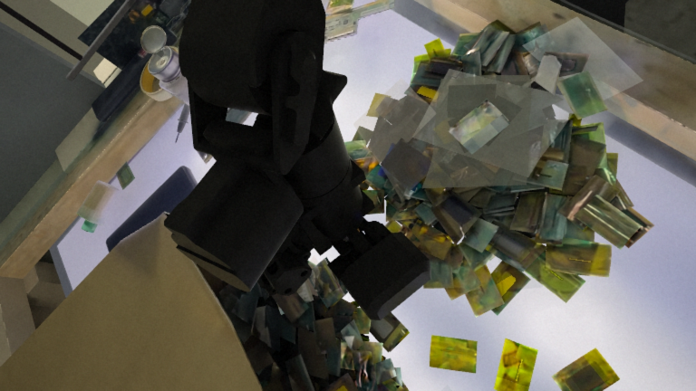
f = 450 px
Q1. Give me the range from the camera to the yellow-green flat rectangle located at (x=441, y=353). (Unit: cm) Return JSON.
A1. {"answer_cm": 40.6}

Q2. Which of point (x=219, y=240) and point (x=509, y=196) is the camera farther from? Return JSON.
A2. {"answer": "point (x=509, y=196)"}

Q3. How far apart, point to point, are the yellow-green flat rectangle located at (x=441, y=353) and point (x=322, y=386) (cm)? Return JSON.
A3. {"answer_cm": 11.7}

